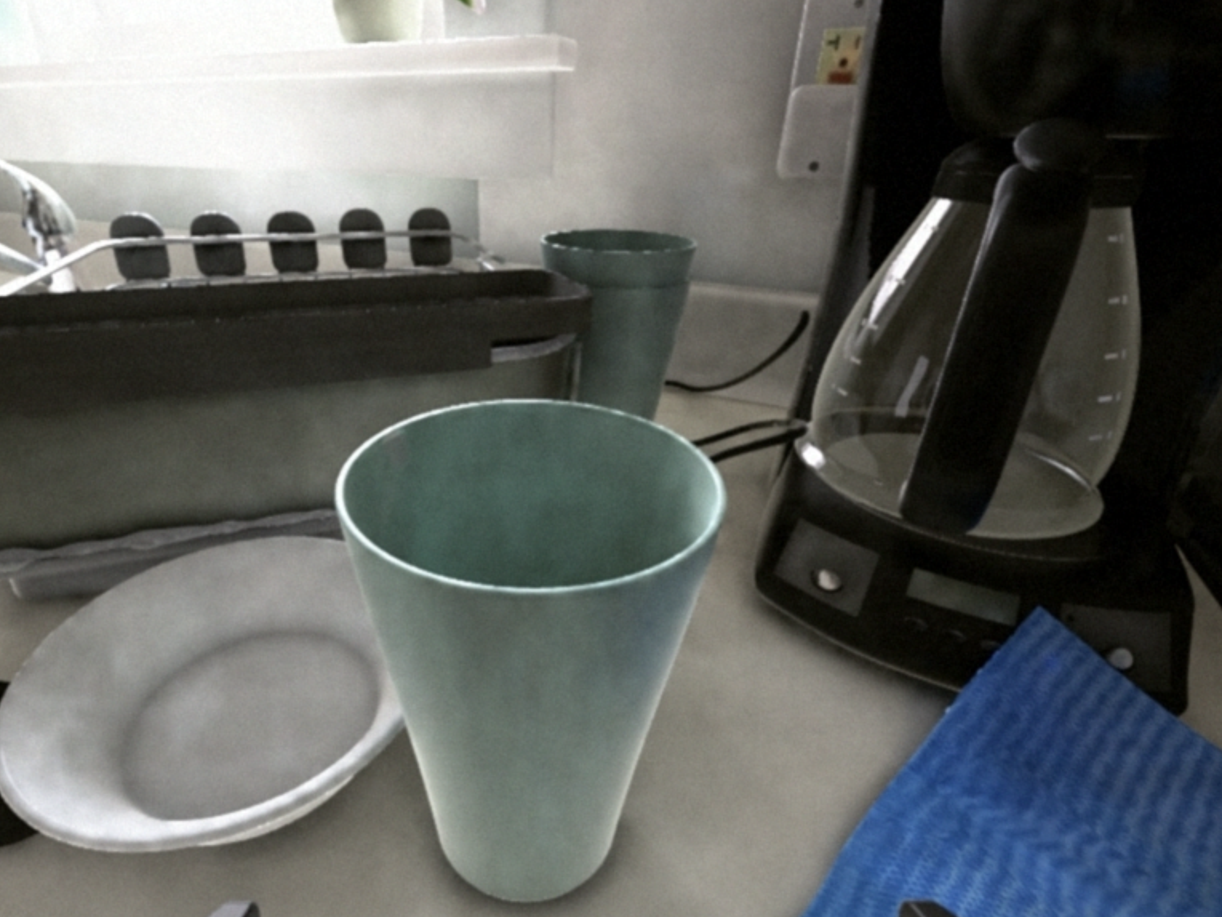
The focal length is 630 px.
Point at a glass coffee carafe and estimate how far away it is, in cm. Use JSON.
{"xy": [917, 384], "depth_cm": 27.0}
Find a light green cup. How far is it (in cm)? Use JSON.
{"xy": [523, 538], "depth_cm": 20.1}
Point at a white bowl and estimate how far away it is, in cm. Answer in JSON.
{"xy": [247, 744], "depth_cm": 22.3}
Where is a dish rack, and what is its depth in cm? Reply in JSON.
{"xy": [146, 333], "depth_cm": 23.3}
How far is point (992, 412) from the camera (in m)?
0.200
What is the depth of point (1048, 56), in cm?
21.1
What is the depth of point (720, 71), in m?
0.479
